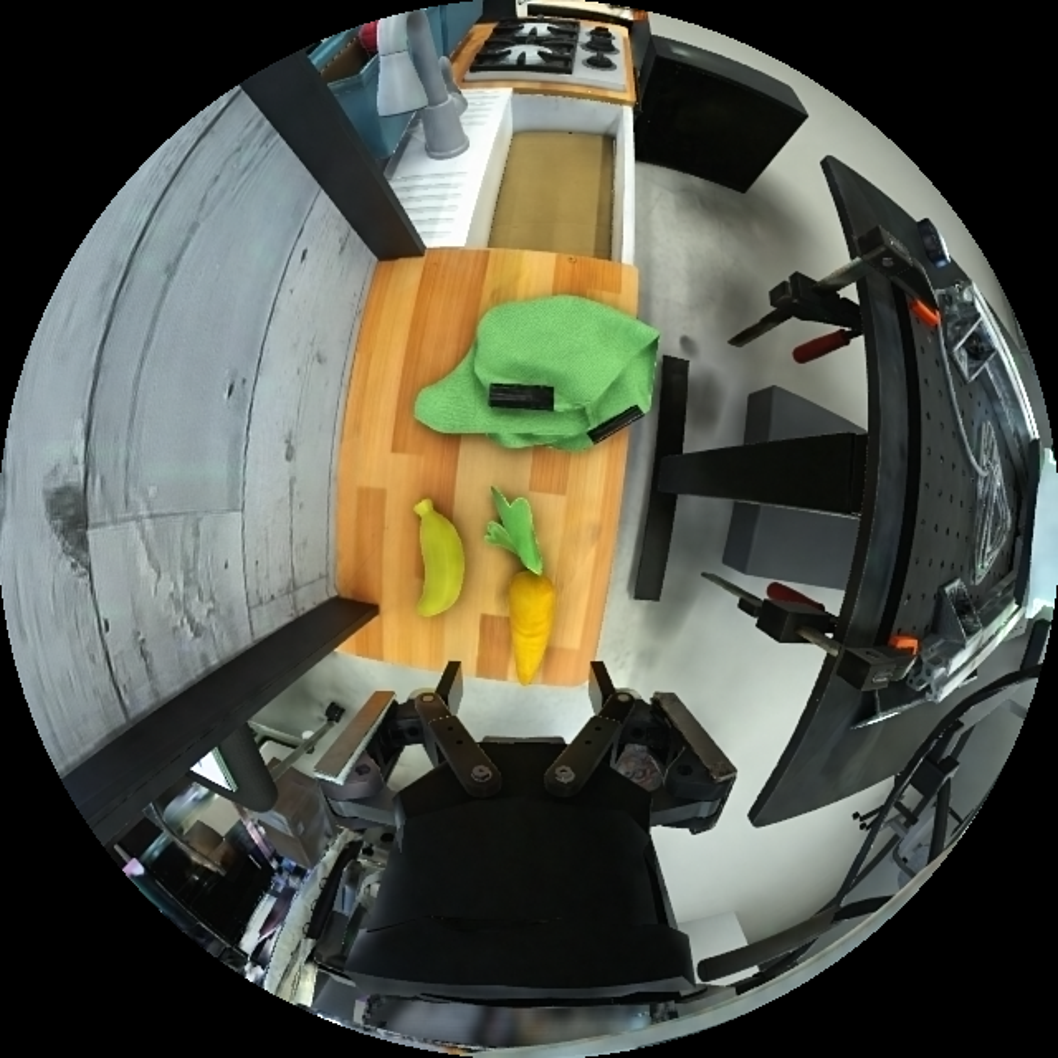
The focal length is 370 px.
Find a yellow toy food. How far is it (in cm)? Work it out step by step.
Location: (438, 594)
Edges: (438, 514), (441, 611)
Apparent span = √((441 - 438)² + (611 - 514)²) = 97 px
Physical span ≈ 7.7 cm
Distance from the camera = focal length · physical span / apparent span = 370 · 7.7 / 97 = 29.4 cm
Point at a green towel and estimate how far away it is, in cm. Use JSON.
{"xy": [546, 384], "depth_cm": 27.0}
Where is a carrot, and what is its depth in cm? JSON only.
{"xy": [526, 600], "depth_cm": 26.6}
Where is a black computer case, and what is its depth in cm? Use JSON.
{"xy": [671, 139], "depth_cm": 57.5}
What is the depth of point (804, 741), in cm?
17.9
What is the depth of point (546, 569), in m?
0.30
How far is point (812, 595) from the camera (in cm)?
90.0
